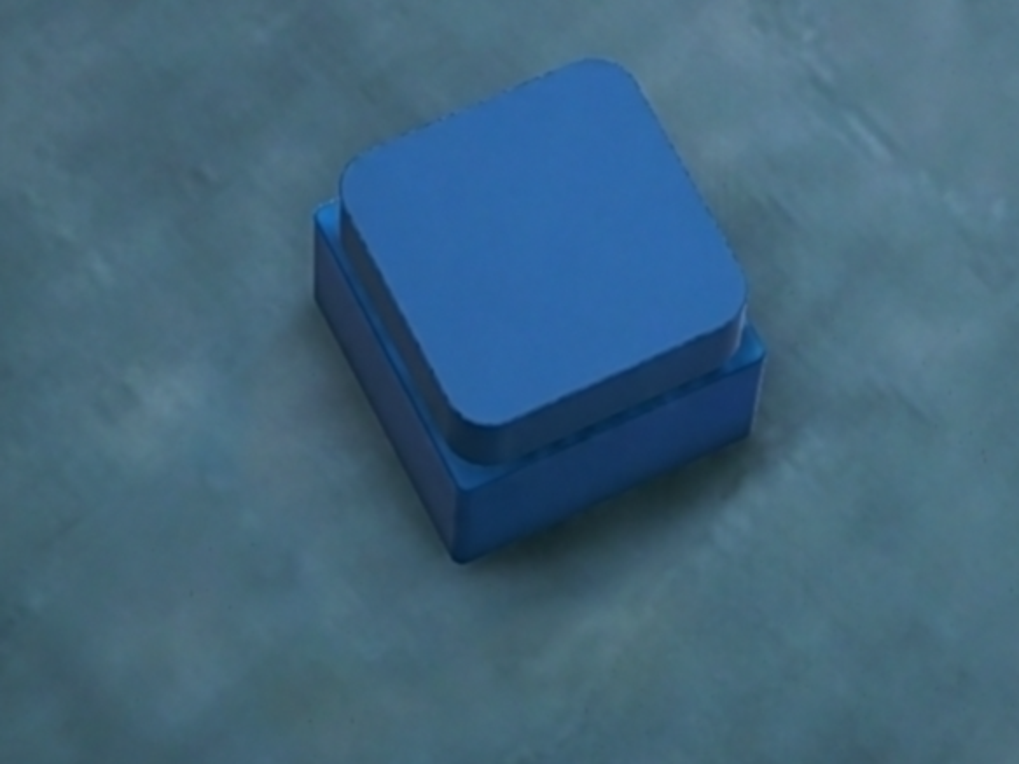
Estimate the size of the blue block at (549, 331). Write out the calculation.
True span: about 7.9 cm
Edges: (451, 113), (622, 492)
Apparent span = sqrt((622 - 451)^2 + (492 - 113)^2) = 416 px
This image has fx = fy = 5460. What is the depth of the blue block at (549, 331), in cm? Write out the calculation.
Depth = focal length * true span / apparent span = 5460 * 7.9 / 416 = 103.7 cm
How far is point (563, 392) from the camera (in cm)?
96.4
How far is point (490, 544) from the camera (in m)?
1.00
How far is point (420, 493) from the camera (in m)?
1.01
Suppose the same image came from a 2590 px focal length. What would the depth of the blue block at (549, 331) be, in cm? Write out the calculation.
Depth = focal length * true span / apparent span = 2590 * 7.9 / 416 = 49.2 cm
